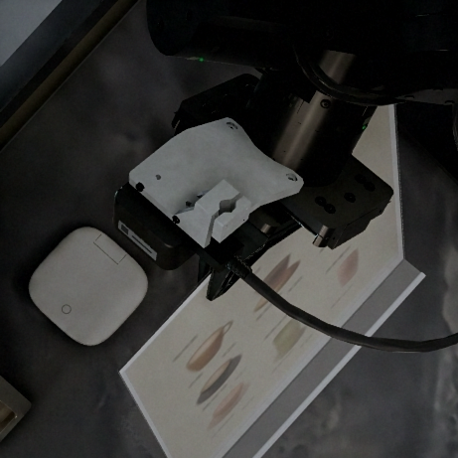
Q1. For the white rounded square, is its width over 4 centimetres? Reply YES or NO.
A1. YES

